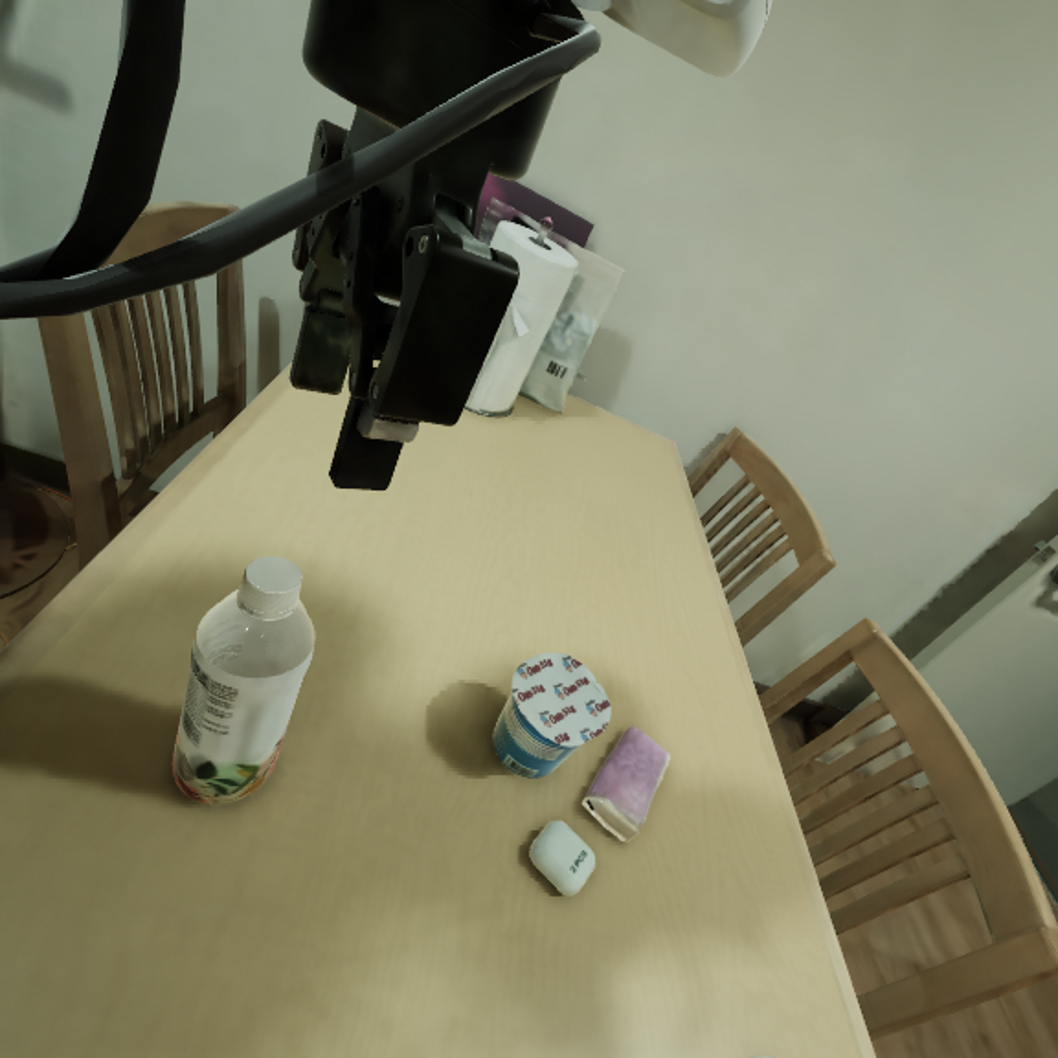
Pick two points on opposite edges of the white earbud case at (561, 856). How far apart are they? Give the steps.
Physical size ≈ 5.2 cm
Endpoints: (539, 834), (585, 880)
Apparent size = √((585 − 539)² + (880 − 834)²) = 65 px
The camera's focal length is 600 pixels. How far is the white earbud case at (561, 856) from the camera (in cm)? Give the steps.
Depth = focal length × physical size / apparent size = 600 × 5.2 / 65 = 48.0 cm
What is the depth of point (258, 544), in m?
0.62
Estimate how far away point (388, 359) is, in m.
0.18
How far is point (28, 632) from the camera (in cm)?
45.6
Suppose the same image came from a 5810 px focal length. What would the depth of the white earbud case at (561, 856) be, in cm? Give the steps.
Depth = focal length × physical size / apparent size = 5810 × 5.2 / 65 = 464.8 cm
